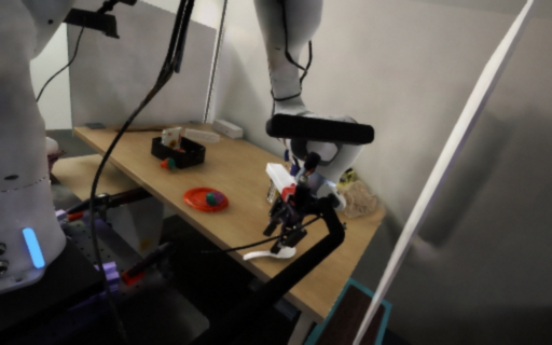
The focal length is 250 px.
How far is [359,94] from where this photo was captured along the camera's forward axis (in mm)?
1149

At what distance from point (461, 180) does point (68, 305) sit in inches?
48.31

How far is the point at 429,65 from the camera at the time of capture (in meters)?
0.991

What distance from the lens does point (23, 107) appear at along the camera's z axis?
0.302 meters

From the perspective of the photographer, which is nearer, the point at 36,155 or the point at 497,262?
the point at 36,155

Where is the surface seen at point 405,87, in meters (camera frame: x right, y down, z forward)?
(0.535, -0.348, 1.048)

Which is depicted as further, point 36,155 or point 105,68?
point 105,68

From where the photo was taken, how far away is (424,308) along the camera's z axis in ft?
3.855

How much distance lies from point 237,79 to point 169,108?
16.52 inches

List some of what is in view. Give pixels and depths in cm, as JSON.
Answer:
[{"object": "red-orange plate", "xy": [199, 205], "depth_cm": 77.2}, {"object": "white box", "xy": [238, 133], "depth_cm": 148.6}, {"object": "translucent white squeeze bottle", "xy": [204, 136], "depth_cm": 127.2}, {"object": "black box", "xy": [188, 160], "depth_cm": 97.1}]

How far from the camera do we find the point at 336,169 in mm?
546

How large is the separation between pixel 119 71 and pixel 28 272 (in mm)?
1001

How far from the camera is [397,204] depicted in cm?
115.2

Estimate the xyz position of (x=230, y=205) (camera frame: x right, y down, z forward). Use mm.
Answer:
(-151, 108, 838)

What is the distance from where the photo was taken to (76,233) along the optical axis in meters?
0.557

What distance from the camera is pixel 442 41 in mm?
956

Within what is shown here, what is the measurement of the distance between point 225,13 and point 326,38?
2.133ft

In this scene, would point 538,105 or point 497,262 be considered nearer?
point 538,105
